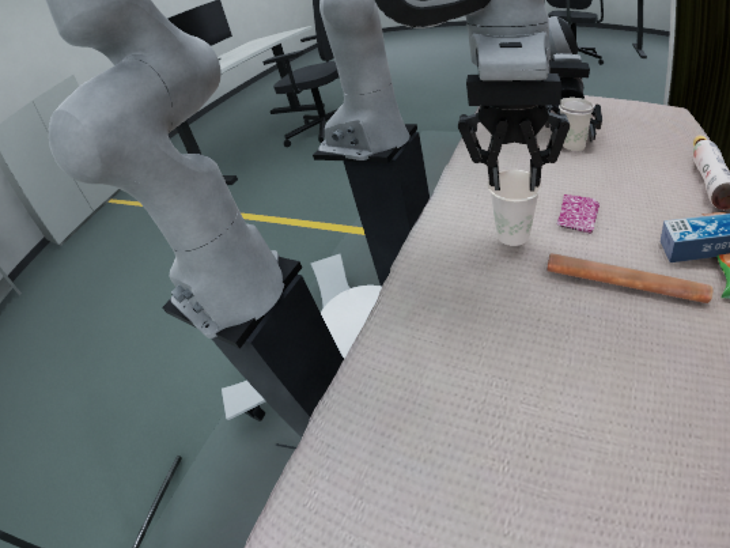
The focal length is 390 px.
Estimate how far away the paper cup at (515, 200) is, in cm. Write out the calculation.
Actual size ~ 10.6 cm
Edges: (515, 169), (515, 245)
Size in the image = 245 - 169 = 76 px
Distance = focal length * actual size / size in the image = 390 * 10.6 / 76 = 54.4 cm
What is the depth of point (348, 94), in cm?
78.2
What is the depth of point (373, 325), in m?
0.504
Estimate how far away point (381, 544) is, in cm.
29.9
